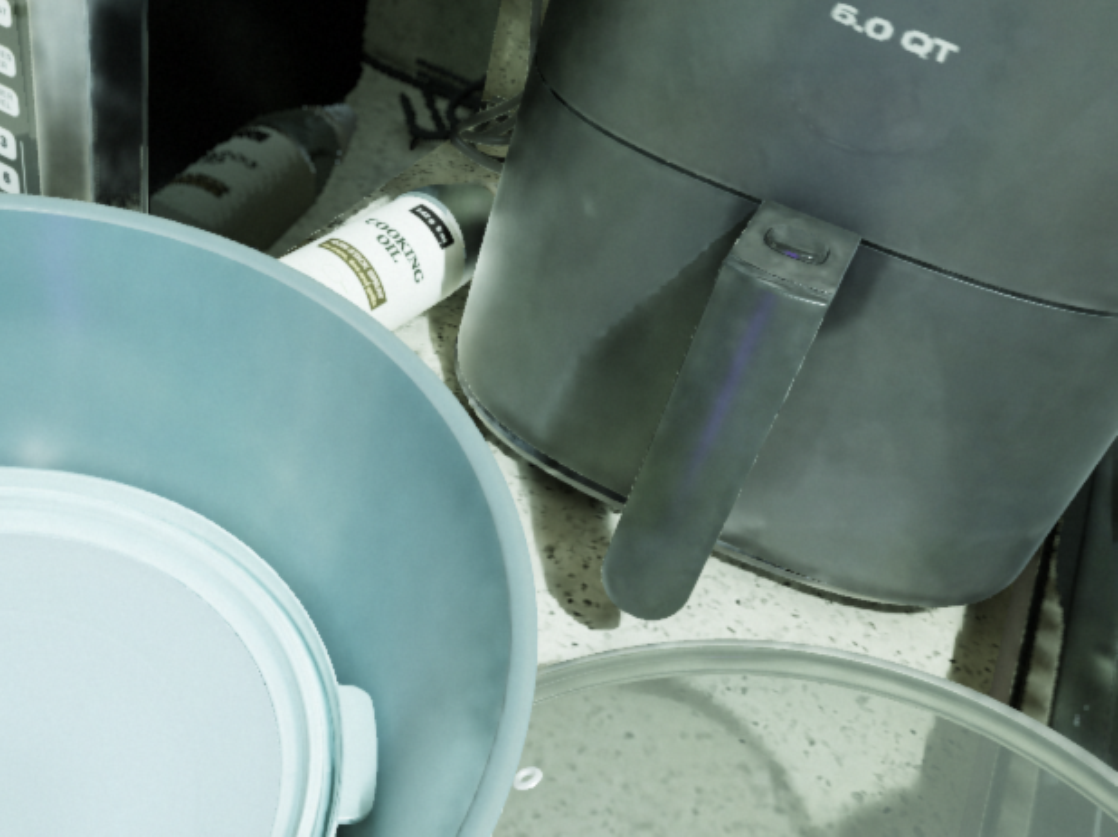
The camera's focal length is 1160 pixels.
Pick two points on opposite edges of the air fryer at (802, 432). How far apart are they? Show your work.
Real size ≈ 23.7 cm
Edges: (472, 284), (1043, 540)
Size in pixels = sqrt((1043 - 472)^2 + (540 - 284)^2) = 626 px
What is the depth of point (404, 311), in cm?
53.0
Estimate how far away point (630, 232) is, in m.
0.413
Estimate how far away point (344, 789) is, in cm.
31.6
